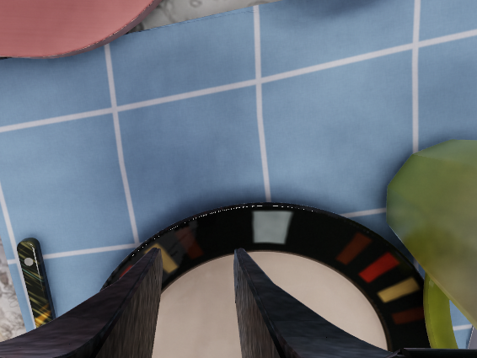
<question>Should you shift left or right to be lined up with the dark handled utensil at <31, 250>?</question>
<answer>Left.</answer>
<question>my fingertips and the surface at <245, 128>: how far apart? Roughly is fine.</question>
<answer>The gap is 4 in.</answer>
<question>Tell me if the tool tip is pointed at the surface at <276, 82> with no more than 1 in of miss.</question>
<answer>No</answer>
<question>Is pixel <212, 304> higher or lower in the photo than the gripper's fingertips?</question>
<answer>In the photo, pixel <212, 304> appears lower than the gripper's fingertips.</answer>
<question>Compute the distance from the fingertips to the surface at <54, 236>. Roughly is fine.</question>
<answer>That's about 6 in.</answer>
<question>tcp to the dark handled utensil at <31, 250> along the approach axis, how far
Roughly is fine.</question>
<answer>2 in from the fingertips.</answer>
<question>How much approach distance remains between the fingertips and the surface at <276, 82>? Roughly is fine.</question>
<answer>5 in more.</answer>
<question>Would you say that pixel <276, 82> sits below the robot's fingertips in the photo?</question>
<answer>No.</answer>
